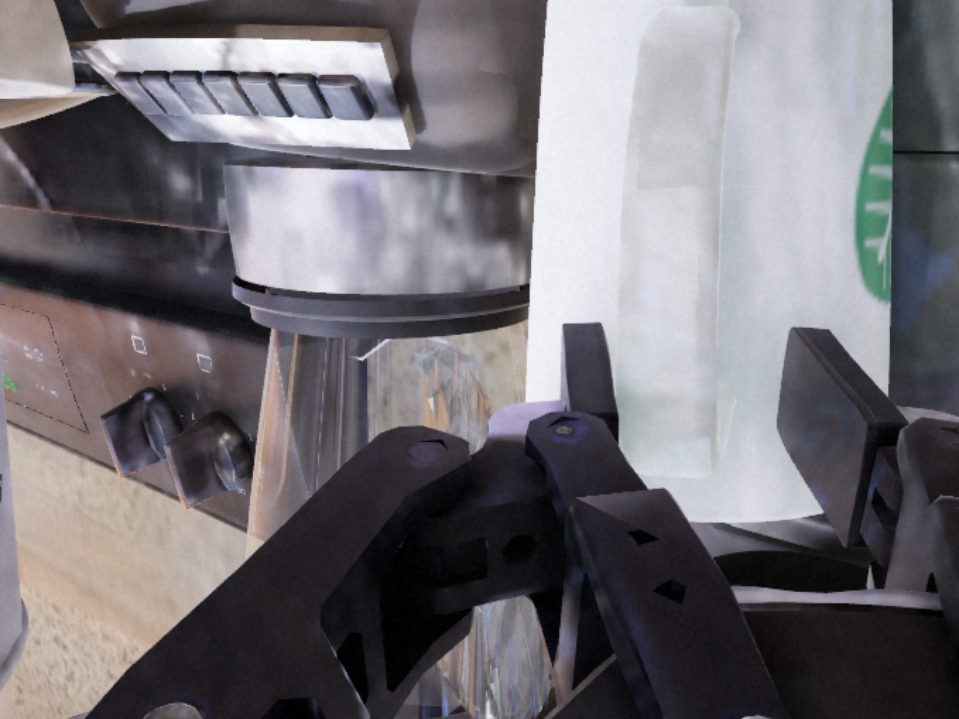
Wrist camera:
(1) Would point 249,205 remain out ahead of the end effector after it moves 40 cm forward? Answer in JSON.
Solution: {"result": false}
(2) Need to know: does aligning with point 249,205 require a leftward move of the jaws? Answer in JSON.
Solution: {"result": true}
